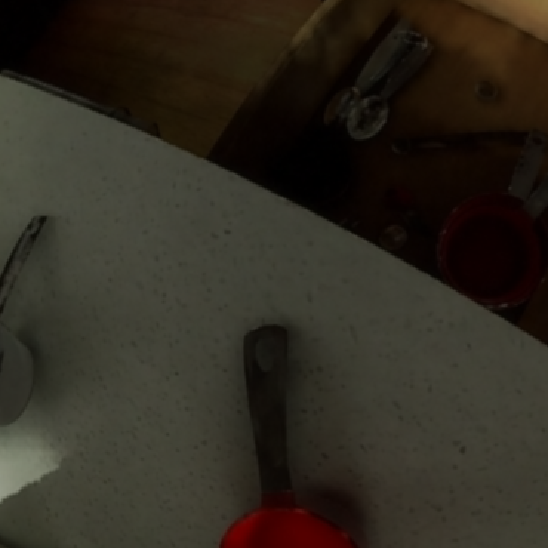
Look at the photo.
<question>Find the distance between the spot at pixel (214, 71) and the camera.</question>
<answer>around 131.1 cm</answer>
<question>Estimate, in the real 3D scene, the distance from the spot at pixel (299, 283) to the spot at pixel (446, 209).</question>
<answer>around 19.4 cm</answer>
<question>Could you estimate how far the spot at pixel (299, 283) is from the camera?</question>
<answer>around 17.2 cm</answer>
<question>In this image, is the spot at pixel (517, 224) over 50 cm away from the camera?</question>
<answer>no</answer>
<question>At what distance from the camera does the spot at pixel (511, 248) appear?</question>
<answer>around 27.3 cm</answer>
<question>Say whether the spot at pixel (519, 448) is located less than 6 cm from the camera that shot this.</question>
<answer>no</answer>
